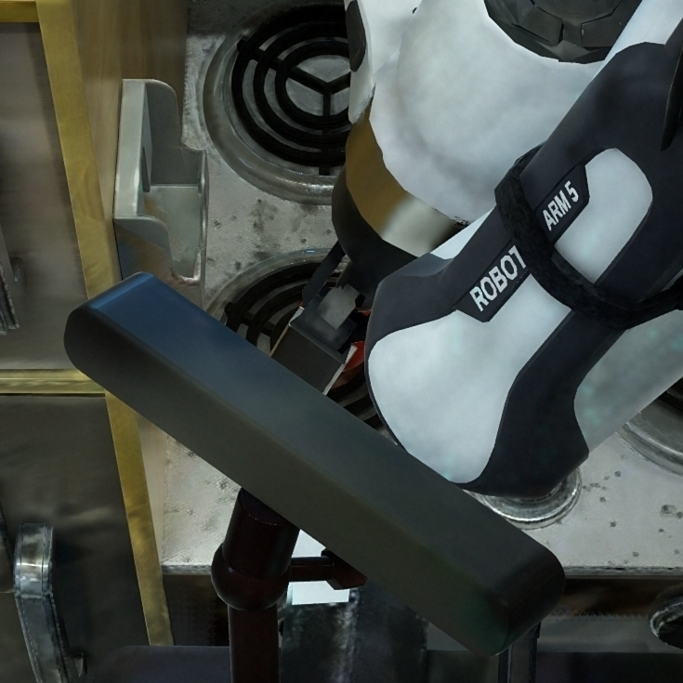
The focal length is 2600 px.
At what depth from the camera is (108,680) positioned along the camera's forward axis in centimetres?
108.5

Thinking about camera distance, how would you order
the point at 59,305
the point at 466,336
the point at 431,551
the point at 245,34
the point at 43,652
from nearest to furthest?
the point at 431,551, the point at 466,336, the point at 59,305, the point at 43,652, the point at 245,34

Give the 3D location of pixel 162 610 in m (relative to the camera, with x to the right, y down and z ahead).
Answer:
(-0.090, 0.135, 1.305)

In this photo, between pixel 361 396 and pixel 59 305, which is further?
pixel 361 396

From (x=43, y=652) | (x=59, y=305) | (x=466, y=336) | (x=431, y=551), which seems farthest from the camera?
(x=43, y=652)

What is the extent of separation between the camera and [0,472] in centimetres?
118.7

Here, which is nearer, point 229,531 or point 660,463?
point 229,531

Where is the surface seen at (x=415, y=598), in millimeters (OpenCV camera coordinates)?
(22, 77, 776)

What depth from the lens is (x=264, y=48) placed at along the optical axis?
1416mm

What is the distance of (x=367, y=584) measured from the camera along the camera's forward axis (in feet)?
3.595

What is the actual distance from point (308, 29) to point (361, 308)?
302 mm

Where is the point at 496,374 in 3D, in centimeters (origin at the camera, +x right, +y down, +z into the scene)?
(5.4, 1.2, 91.0)

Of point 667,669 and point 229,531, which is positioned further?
point 667,669

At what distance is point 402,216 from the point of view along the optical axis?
1.063m

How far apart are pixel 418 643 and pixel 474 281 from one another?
0.811 feet

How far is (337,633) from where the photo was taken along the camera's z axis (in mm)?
1085

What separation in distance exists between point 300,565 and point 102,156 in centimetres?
23.0

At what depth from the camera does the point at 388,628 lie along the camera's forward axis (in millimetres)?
1088

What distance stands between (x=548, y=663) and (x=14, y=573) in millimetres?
278

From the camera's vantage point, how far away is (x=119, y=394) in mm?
823

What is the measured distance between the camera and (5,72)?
0.931m

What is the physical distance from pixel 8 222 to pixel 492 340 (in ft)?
0.716

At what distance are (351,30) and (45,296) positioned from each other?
0.174 meters
